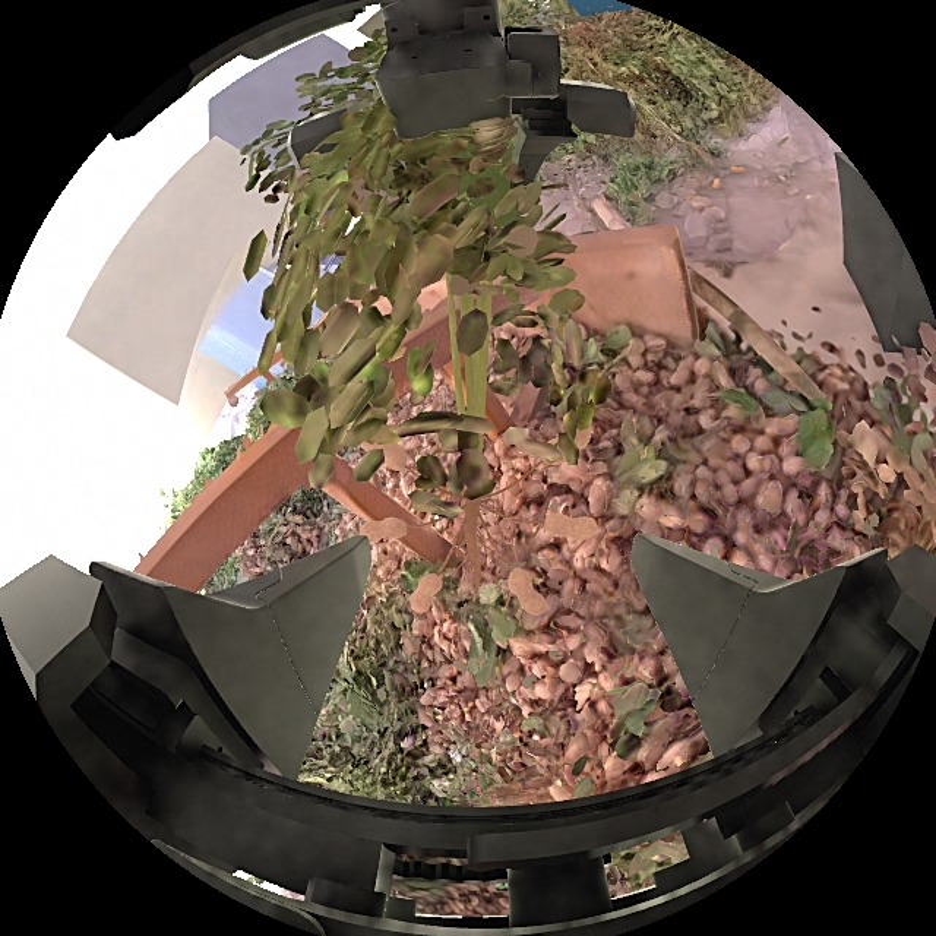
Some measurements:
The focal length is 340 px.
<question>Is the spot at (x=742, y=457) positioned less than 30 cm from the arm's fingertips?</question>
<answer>Yes</answer>
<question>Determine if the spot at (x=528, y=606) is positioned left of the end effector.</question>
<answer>No</answer>
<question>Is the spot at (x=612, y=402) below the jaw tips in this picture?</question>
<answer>No.</answer>
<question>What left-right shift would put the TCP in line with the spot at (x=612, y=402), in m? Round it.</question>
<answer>0.12 m right or so.</answer>
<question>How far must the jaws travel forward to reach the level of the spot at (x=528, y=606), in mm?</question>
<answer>68 mm along the approach axis.</answer>
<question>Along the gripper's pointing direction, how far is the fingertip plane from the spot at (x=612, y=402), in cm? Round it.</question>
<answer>21 cm in the pointing direction.</answer>
